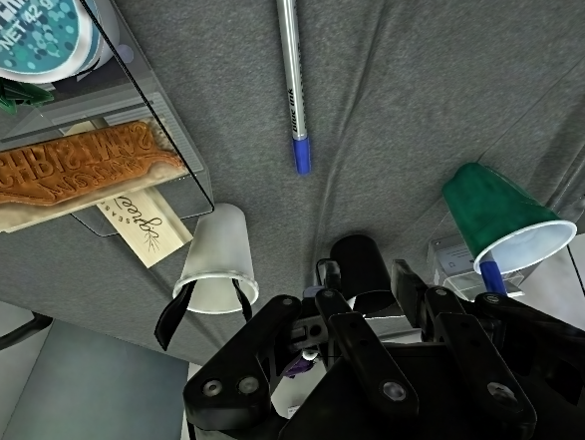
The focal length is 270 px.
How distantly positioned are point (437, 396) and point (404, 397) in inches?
0.56

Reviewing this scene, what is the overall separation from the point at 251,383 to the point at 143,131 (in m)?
0.221

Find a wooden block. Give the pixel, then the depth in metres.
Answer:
(38, 195), 0.197 metres

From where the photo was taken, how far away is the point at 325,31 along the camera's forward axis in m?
0.223

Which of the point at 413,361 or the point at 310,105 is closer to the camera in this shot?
the point at 413,361

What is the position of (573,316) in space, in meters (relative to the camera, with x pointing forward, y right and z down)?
(0.762, 0.802, 0.276)

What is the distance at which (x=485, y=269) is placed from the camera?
29.0 cm

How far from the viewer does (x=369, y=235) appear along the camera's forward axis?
0.444 m

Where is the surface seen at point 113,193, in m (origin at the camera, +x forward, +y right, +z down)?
(0.220, -0.142, -0.021)

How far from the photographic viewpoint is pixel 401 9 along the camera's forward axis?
217mm

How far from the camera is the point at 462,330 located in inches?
3.39

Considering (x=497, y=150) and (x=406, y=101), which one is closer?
(x=406, y=101)

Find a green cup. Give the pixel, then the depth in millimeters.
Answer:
[498, 220], 280 millimeters

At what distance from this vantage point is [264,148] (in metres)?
0.297

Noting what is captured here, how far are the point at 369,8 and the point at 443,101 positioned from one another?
0.406 ft

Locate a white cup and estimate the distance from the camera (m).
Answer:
(210, 242), 0.298 m

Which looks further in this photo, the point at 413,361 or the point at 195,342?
the point at 195,342

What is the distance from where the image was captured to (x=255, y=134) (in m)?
0.283

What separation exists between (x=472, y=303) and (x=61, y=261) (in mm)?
501

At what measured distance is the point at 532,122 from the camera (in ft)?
1.019
